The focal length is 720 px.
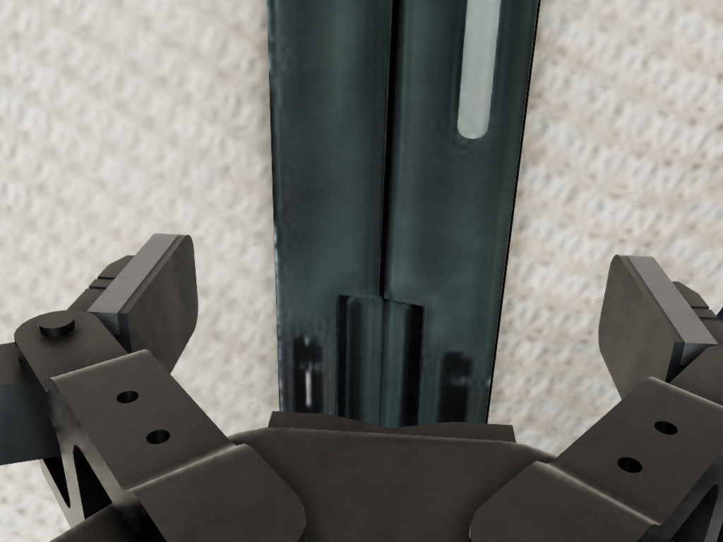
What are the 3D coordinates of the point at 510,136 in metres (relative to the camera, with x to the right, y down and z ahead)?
(0.036, -0.033, 0.177)

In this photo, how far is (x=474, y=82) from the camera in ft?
0.562

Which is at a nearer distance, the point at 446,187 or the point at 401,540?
the point at 401,540

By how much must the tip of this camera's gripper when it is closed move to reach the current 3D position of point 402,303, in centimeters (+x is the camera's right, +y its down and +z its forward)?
(0.4, 0.8, 4.4)

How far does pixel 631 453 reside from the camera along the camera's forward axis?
3.04 inches

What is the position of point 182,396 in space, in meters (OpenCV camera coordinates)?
(-0.021, 0.015, 0.085)

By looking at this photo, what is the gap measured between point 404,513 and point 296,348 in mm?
132

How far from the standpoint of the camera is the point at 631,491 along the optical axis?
2.83 inches

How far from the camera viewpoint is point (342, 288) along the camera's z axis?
0.648 feet

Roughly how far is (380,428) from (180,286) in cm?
6.6

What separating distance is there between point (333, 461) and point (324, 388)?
129 mm

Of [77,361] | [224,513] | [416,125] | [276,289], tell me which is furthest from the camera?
[276,289]

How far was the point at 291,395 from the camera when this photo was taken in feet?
0.701

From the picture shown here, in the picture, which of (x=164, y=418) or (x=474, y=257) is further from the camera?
(x=474, y=257)

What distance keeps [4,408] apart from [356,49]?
0.110 metres

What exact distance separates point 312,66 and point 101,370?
0.106m

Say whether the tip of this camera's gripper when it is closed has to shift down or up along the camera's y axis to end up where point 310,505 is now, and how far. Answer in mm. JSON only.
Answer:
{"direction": "down", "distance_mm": 24}

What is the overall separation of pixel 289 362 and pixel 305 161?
0.197ft

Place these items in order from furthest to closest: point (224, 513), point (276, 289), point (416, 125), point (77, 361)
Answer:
1. point (276, 289)
2. point (416, 125)
3. point (77, 361)
4. point (224, 513)

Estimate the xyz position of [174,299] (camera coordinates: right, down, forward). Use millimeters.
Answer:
(-36, 6, 139)

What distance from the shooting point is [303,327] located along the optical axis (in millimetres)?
203

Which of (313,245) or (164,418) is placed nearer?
(164,418)

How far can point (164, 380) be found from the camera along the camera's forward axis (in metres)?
0.087

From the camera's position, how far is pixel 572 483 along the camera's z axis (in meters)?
0.069

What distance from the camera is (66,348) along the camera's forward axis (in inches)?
4.06

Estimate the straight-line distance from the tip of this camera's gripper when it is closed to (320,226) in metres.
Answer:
0.040

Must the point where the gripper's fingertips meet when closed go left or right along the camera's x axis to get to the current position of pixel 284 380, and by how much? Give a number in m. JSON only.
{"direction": "left", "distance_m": 0.030}
